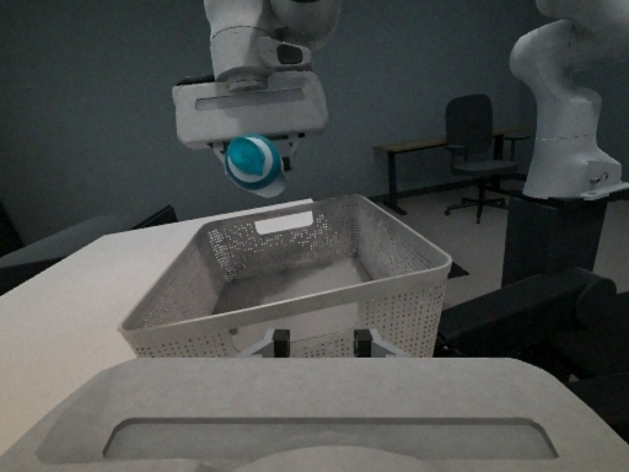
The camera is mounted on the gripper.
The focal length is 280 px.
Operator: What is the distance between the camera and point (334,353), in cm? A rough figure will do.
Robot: 25 centimetres
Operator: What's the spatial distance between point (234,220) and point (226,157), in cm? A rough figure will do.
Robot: 23 centimetres
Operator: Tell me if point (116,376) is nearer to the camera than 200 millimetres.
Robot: Yes
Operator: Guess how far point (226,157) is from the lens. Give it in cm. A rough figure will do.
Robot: 32 centimetres
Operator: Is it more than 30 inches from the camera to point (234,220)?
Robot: No
